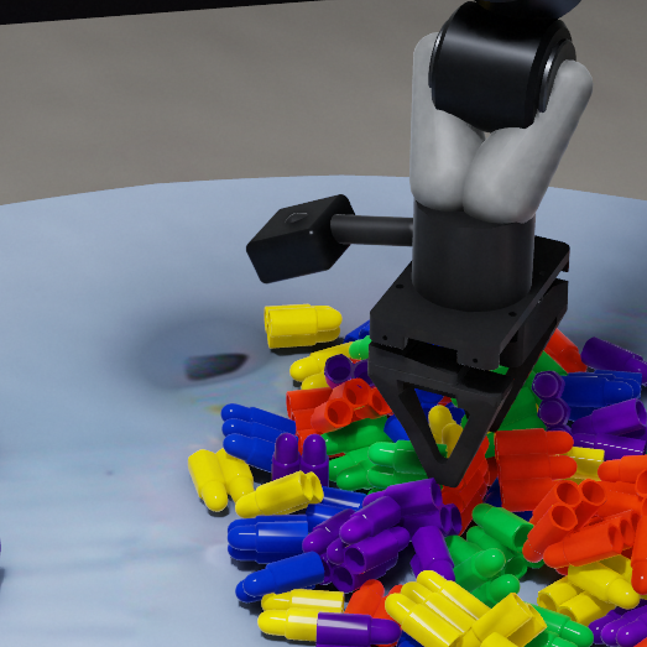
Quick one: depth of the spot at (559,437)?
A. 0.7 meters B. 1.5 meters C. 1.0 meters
B
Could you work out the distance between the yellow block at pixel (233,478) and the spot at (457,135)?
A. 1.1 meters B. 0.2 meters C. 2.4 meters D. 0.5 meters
B
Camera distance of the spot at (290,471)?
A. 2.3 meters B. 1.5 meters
B
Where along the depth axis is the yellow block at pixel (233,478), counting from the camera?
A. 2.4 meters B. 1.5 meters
B
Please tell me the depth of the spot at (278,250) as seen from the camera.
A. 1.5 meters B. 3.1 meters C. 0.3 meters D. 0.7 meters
A
